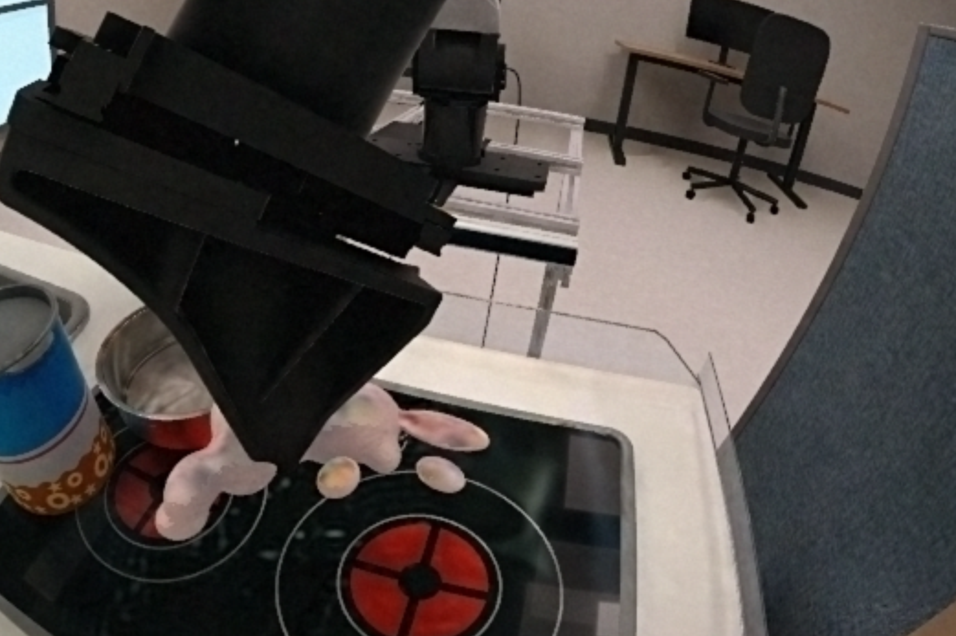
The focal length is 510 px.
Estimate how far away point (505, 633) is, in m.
0.15
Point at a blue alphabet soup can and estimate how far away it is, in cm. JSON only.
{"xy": [59, 464], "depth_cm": 14.9}
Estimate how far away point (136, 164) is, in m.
0.07
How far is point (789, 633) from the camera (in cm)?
24.5
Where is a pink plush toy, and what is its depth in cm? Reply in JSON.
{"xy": [345, 435], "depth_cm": 14.9}
